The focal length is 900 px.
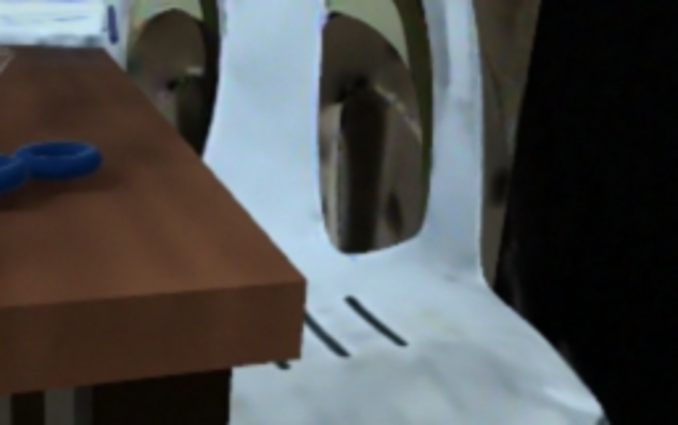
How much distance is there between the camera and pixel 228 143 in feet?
3.012

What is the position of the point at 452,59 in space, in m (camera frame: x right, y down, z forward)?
(0.120, -0.164, 0.976)

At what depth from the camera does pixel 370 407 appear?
675mm

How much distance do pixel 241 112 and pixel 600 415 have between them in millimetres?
443

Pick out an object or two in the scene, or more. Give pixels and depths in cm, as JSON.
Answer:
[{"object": "open white notebook", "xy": [83, 22], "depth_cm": 47.7}, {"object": "white plastic chair", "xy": [455, 360], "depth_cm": 73.3}]

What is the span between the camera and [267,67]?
36.73 inches

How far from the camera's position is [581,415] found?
75.9 centimetres

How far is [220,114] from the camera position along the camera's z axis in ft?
2.983

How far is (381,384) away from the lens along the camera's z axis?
693 millimetres

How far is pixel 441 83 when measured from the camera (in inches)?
38.39

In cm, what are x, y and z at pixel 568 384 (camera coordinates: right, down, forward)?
(19.5, 14.7, 79.9)

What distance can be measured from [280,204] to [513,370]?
0.319 meters

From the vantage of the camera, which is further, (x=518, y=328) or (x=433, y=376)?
(x=518, y=328)

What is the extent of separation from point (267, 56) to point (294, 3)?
0.198 feet

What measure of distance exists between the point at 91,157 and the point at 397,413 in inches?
18.67

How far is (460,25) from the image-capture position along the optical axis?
97.1cm

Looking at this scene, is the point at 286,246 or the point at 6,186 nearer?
the point at 6,186
